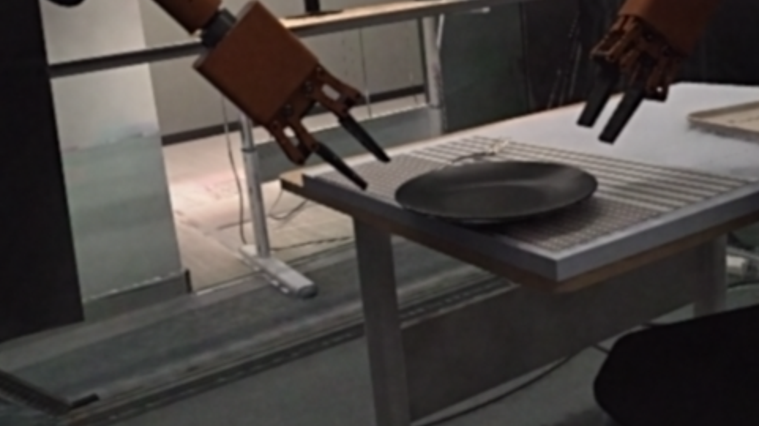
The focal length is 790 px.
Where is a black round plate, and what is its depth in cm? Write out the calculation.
Position in the image: (458, 202)
Opposite edges: (394, 194), (591, 194)
Size in the image = 591 - 394 = 197 px
True size ≈ 20.0 cm
Distance from the camera = focal length * true size / size in the image = 790 * 20.0 / 197 = 80.2 cm
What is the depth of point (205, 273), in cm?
256.1
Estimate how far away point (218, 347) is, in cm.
200.7
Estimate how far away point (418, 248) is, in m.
2.556
